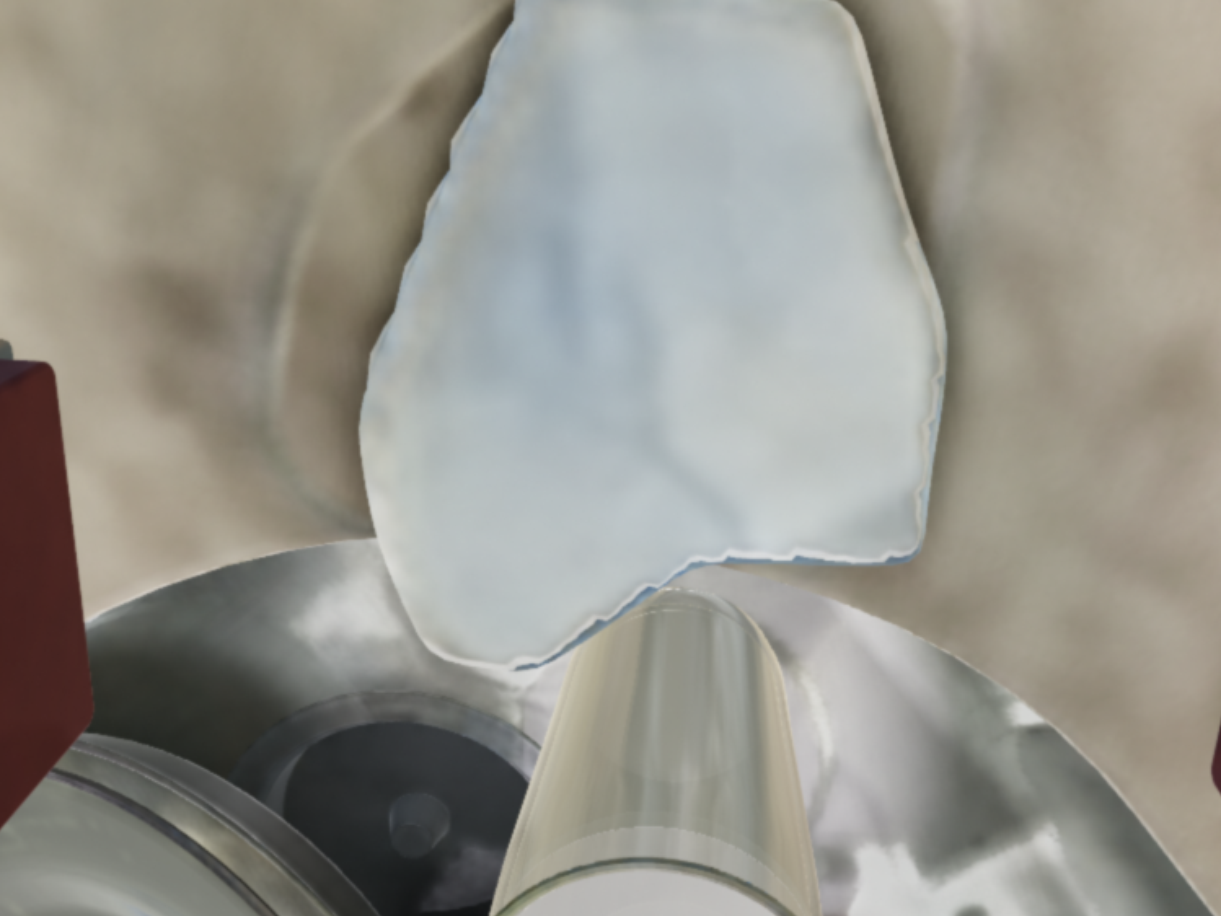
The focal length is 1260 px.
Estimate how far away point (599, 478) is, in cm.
12.1
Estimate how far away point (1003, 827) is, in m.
0.349
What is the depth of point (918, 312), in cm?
11.5
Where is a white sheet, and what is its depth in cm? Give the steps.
Location: (659, 178)
Edge pixels: (370, 362), (907, 209)
Size in pixels = √((907 - 370)² + (362 - 209)²) = 558 px
Real size ≈ 5.0 cm
Distance from the camera = focal length × real size / size in pixels = 1260 × 5.0 / 558 = 11.3 cm
